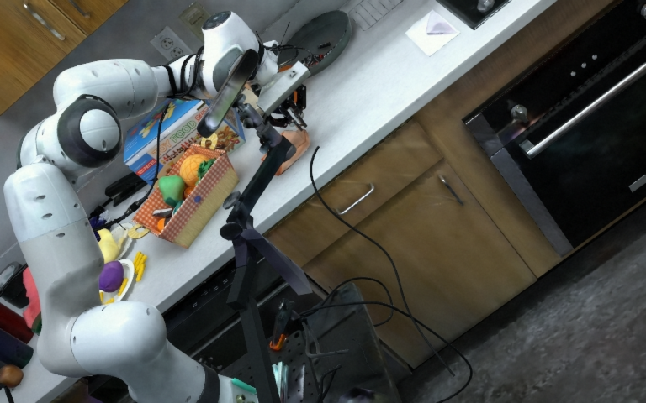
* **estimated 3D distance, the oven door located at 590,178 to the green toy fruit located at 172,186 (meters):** 1.09
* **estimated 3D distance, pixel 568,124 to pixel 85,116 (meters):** 1.10
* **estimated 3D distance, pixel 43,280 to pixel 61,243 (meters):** 0.07
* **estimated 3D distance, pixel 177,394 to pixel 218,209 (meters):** 0.67
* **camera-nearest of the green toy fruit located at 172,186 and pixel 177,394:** pixel 177,394
